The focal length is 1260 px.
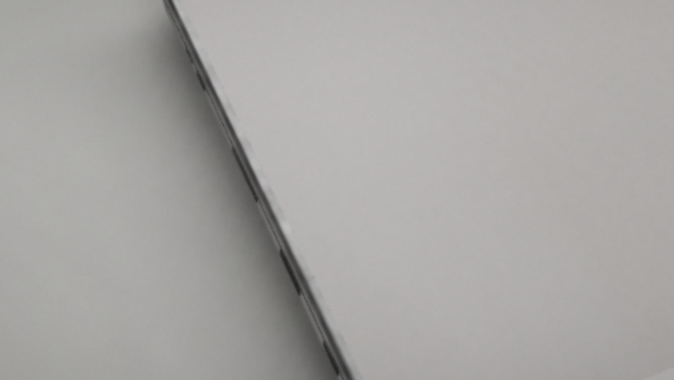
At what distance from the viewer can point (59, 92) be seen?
27.1cm

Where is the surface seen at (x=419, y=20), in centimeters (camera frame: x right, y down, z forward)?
(1.6, -3.3, 25.0)

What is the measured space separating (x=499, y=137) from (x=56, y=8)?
108 millimetres

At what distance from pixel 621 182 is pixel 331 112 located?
0.182ft

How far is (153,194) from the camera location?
258 mm

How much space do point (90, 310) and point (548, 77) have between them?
10.0cm

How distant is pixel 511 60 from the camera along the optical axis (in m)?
0.24

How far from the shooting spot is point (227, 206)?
0.843 ft

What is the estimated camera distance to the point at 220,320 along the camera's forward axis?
0.24 m

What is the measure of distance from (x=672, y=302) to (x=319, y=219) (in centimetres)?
6.4

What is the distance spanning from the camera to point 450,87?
24.2cm

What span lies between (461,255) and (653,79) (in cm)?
5.4

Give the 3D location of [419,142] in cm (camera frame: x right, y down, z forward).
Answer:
(1.5, -0.9, 23.6)

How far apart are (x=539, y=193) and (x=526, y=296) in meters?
0.02

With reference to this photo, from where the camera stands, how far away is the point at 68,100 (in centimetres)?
27.0

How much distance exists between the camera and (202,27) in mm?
250

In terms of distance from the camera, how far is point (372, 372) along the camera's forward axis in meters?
0.21

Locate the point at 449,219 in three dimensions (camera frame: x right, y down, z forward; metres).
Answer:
(0.020, 0.005, 0.228)
